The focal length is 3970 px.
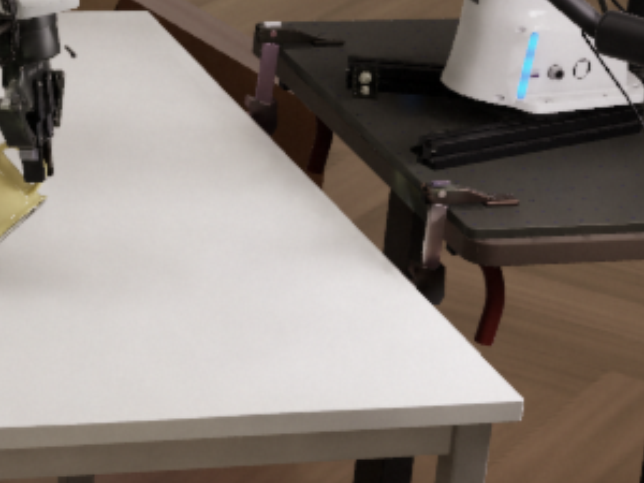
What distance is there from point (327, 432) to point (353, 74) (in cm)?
74.1

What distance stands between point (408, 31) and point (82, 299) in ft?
2.73

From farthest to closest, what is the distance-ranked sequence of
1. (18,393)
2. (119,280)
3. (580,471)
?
(580,471) → (119,280) → (18,393)

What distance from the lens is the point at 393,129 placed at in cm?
431.8

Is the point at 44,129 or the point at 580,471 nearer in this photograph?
the point at 44,129

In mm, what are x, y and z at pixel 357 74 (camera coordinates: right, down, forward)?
(39, -186, 4417)

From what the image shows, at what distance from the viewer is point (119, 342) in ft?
12.65

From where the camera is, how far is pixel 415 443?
150.20 inches

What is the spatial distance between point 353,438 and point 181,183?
0.59 m

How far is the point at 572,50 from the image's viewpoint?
4.30 m

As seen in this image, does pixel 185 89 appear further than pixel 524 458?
No

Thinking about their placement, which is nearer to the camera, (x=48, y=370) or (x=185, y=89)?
(x=48, y=370)

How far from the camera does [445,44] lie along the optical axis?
4616mm

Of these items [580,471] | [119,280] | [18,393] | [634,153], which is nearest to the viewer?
[18,393]

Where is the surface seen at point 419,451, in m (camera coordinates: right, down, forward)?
(0.094, 0.202, 3.820)

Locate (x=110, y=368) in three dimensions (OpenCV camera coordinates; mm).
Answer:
(-202, 121, 3794)

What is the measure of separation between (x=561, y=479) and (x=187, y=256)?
1494mm

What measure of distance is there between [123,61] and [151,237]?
1.883ft

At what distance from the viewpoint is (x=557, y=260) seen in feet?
13.42

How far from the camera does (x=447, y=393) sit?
381.7cm

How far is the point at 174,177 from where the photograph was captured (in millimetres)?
4310

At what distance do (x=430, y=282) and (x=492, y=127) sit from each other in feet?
0.74

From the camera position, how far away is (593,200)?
164.29 inches
